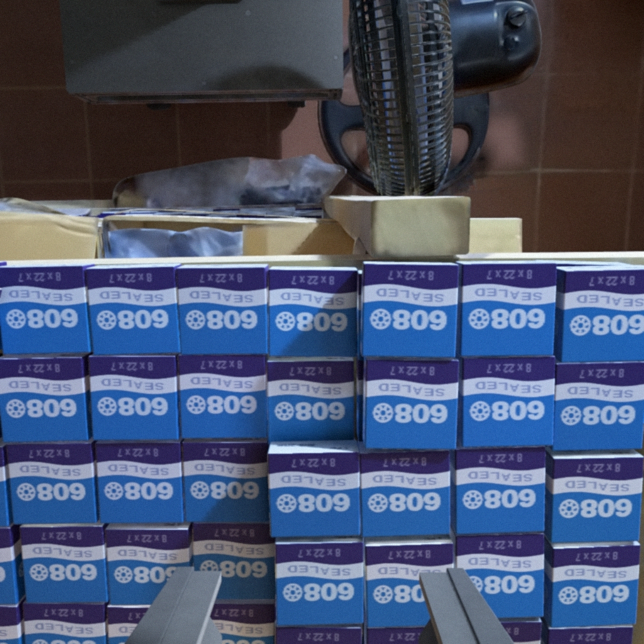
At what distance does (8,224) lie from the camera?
544 millimetres

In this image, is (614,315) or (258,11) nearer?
(614,315)

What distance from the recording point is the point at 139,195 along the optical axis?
1533 mm

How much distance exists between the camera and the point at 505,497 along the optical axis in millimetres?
253

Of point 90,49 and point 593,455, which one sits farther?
point 90,49

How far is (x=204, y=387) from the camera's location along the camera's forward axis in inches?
10.30

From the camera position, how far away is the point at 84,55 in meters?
1.297

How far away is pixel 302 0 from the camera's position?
1.280m

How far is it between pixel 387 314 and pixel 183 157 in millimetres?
1617

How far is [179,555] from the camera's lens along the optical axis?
10.78 inches

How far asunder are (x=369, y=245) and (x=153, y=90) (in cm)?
118.8

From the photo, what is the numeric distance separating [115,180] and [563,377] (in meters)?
1.695

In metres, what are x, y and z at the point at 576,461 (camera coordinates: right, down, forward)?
(0.099, 0.054, 0.250)

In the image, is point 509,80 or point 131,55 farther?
point 131,55

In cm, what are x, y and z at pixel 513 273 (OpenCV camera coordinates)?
(7.2, -1.8, 23.9)

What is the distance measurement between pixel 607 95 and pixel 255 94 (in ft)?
3.182

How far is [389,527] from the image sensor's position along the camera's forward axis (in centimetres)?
25.6
